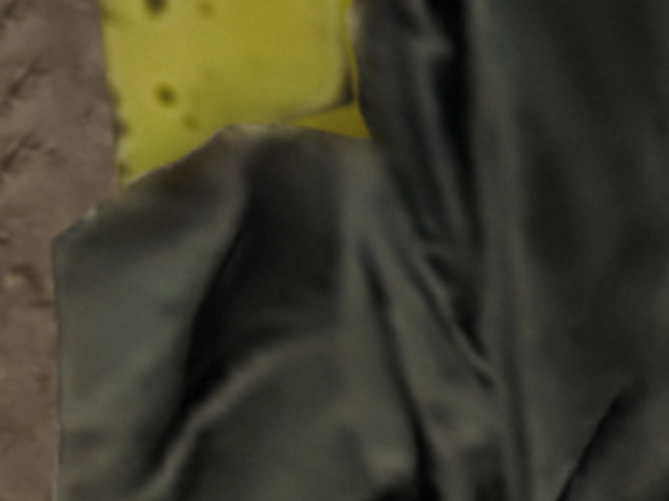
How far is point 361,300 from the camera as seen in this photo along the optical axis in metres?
0.26

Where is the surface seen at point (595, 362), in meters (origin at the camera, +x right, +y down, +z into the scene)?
(0.048, 0.021, 0.253)

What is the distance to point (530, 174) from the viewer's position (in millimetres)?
253

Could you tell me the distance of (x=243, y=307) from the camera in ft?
0.86

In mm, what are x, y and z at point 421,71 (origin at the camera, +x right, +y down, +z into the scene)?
(16, -32, 256)

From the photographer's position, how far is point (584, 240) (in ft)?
0.83

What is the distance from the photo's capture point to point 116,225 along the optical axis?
0.864ft

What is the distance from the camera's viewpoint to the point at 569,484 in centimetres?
25.3

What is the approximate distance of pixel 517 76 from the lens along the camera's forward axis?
0.25 meters

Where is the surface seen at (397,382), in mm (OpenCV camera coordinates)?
(12, 24, 257)

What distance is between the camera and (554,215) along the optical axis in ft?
0.83

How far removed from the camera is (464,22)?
10.04 inches
